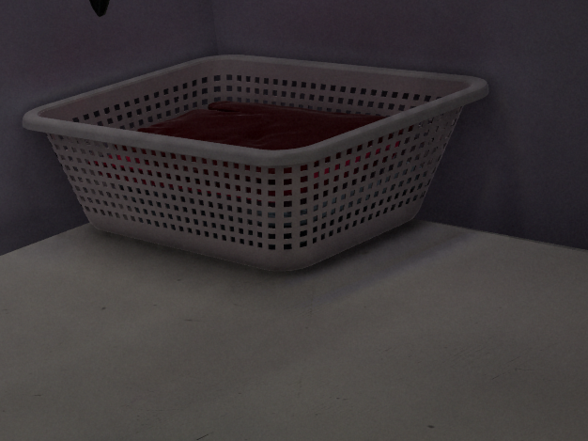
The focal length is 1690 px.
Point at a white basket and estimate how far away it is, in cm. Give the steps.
Pixel: (112, 212)
Edge pixels: (50, 143), (432, 178)
Size in the image = √((432 − 50)² + (178 − 143)²) = 384 px
Actual size ≈ 33.3 cm
Distance from the camera = focal length × actual size ÷ size in the image = 1690 × 33.3 ÷ 384 = 146.6 cm
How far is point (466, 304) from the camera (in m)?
1.238
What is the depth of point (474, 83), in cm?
141.1
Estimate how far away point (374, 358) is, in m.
1.161
